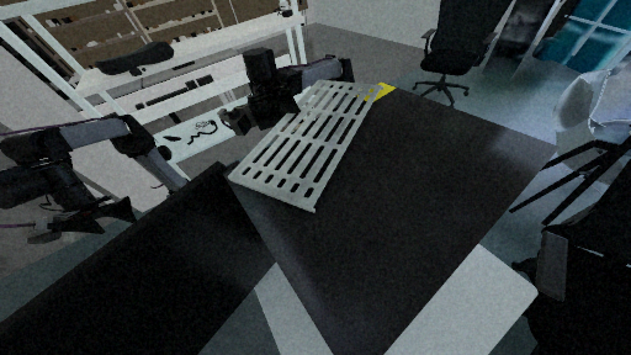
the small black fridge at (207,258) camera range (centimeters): 45.1
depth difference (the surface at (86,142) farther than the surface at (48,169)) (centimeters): 8.1
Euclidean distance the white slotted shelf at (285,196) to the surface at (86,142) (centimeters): 60.8
